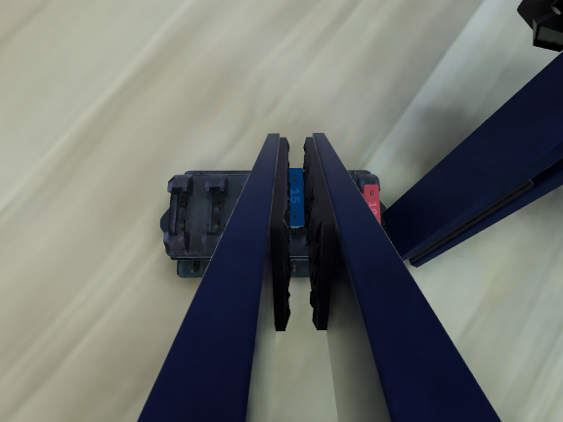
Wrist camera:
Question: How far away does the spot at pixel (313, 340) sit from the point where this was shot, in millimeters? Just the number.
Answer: 131

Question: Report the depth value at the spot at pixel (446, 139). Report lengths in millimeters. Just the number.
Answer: 146

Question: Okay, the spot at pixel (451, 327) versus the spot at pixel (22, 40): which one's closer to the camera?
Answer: spot at pixel (451, 327)

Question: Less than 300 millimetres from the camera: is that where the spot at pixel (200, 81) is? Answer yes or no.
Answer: yes

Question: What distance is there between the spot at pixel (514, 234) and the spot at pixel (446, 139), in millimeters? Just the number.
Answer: 59

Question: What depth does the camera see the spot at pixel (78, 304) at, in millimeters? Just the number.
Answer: 139

